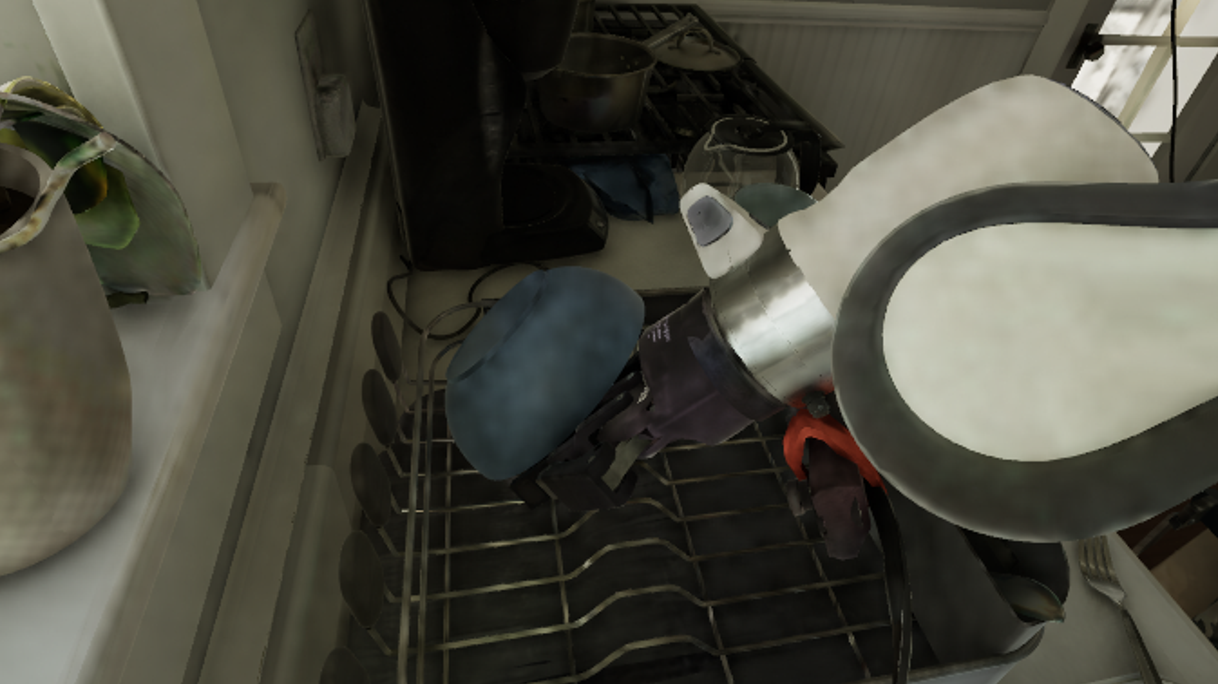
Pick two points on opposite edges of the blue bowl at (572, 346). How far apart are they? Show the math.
True size ≈ 15.2 cm
Edges: (461, 451), (614, 276)
Size in the image = √((614 − 461)² + (451 − 276)²) = 232 px
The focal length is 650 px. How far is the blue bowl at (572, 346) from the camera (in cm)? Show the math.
Depth = focal length × true size ÷ size in the image = 650 × 15.2 ÷ 232 = 42.6 cm
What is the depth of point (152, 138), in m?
0.257
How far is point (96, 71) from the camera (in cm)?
23.8
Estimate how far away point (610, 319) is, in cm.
41.6
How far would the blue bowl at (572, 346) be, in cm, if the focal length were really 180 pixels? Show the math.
Depth = focal length × true size ÷ size in the image = 180 × 15.2 ÷ 232 = 11.8 cm
